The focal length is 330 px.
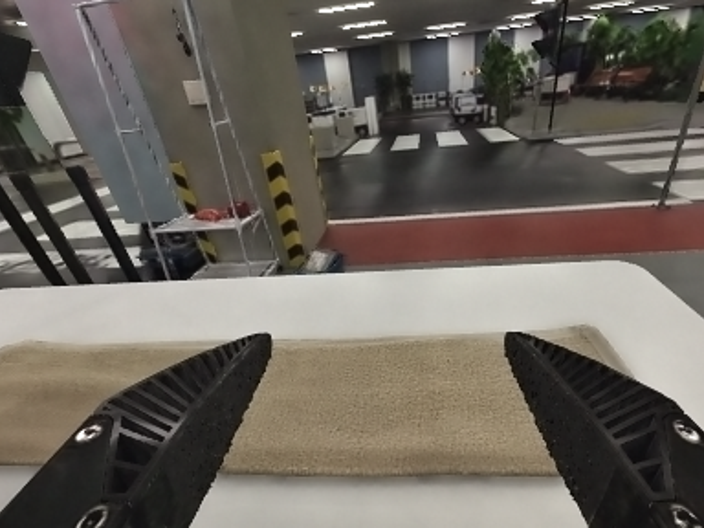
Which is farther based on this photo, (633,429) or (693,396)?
(693,396)

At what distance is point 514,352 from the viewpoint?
0.116 m

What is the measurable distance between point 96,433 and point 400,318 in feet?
1.274

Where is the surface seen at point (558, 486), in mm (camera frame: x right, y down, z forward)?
(161, 175, 239)

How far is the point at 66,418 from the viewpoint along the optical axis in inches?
15.29

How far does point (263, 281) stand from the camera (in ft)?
1.988

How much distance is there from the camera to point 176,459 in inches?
3.37

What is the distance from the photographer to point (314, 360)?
0.398 m

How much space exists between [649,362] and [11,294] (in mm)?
1041

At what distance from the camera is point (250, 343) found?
0.404ft

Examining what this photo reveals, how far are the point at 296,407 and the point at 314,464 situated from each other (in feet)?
0.216

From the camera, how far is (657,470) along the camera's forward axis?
0.068m

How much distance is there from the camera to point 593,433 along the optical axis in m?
0.078

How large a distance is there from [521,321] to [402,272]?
0.693 feet

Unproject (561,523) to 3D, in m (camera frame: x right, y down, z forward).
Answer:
(0.151, 0.187, 0.219)

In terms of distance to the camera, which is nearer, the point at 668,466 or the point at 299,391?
the point at 668,466

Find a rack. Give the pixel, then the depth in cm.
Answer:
(239, 224), 193.9 cm

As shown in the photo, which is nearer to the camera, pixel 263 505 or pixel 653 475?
pixel 653 475
